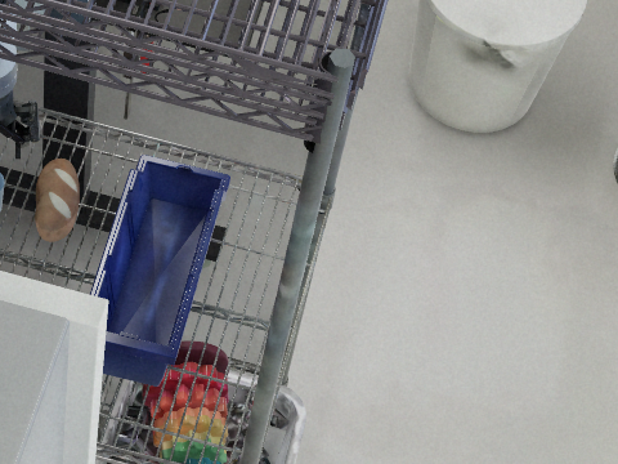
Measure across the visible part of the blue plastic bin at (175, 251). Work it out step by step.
True span: about 13.8 cm
Edge pixels: (103, 255), (198, 284)
Span in the image = sqrt((198 - 103)^2 + (284 - 255)^2) = 99 px
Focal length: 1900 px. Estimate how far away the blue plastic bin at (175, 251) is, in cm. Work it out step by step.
Distance from the camera = focal length * true span / span in the image = 1900 * 13.8 / 99 = 264.8 cm
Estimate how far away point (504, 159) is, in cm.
390.4
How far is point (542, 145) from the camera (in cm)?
393.8
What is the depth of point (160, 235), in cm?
282.7
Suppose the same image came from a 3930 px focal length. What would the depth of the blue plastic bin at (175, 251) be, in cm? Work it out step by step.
Distance from the camera = focal length * true span / span in the image = 3930 * 13.8 / 99 = 547.8 cm
